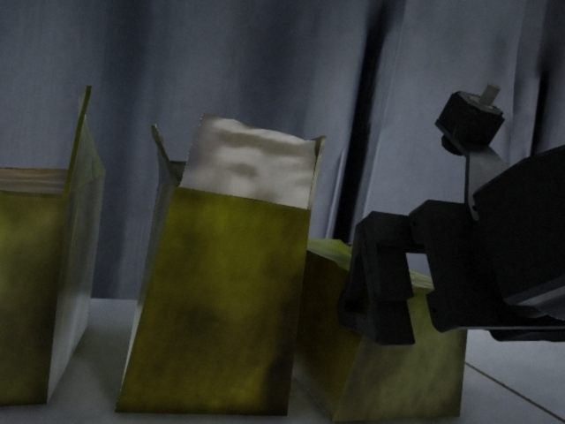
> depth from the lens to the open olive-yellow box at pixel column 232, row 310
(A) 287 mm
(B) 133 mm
A
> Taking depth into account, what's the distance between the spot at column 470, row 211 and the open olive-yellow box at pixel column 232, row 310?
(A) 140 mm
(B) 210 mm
A
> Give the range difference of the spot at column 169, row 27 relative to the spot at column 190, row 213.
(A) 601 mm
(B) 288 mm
B
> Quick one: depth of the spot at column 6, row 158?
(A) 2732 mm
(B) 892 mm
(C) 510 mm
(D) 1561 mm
C
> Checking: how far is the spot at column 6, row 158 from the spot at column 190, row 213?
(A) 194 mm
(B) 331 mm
B
